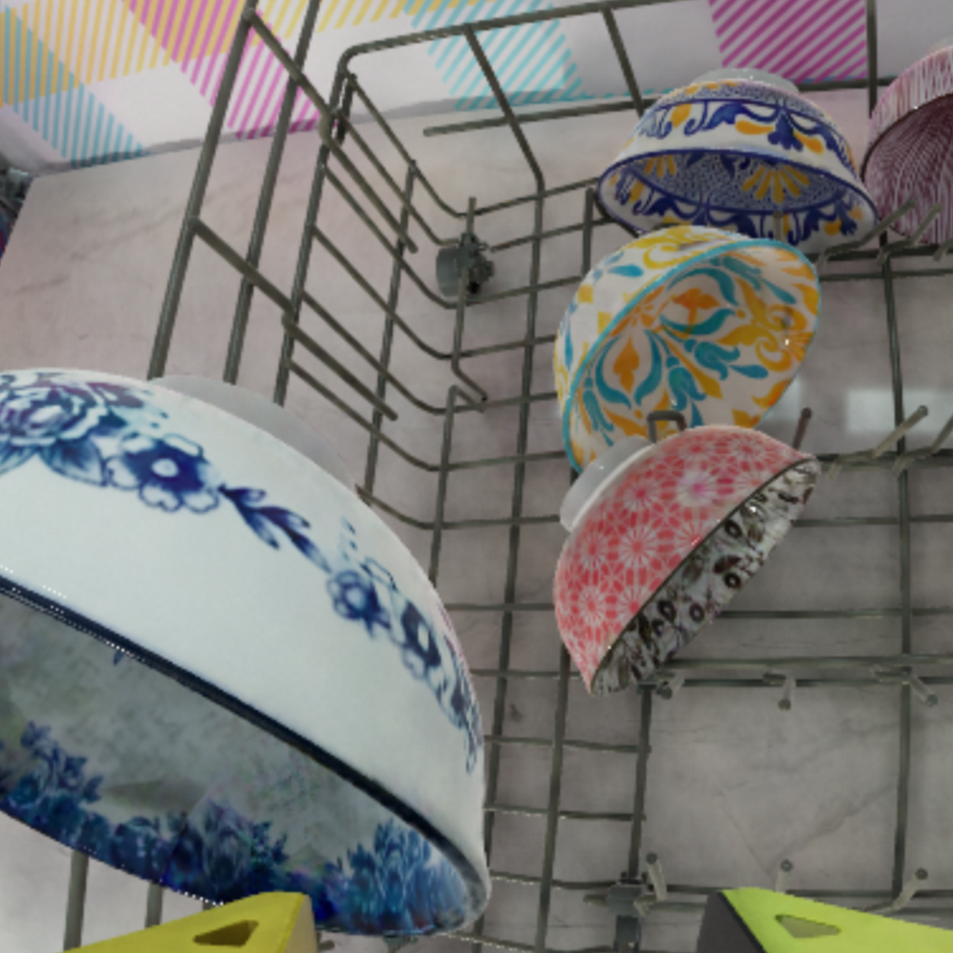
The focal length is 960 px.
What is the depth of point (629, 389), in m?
0.41
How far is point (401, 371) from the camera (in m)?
0.53
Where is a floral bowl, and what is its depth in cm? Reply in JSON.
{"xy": [320, 700], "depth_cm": 8.7}
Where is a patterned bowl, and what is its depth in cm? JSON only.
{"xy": [705, 490], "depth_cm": 29.4}
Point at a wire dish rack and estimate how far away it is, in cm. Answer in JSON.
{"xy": [462, 267], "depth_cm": 49.0}
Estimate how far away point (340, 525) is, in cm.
10.7
